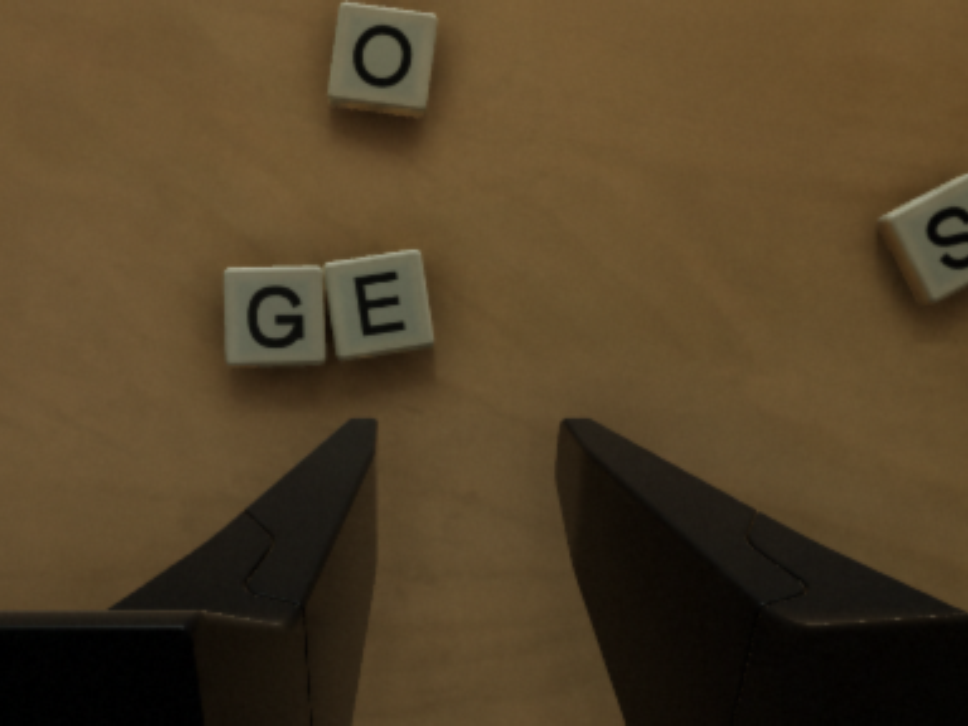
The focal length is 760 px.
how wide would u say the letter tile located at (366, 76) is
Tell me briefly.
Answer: I'd say 18 mm.
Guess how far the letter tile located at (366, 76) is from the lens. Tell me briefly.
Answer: Roughly 141 mm from the viewpoint.
